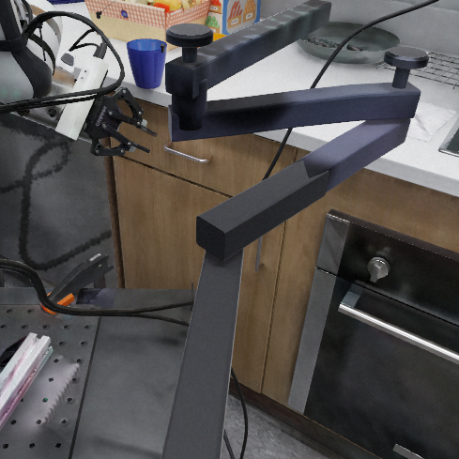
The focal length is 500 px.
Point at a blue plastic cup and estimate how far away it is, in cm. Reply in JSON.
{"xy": [149, 77], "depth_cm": 96.4}
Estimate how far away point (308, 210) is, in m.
0.948
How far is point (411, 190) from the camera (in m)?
0.815
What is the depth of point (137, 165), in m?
1.145
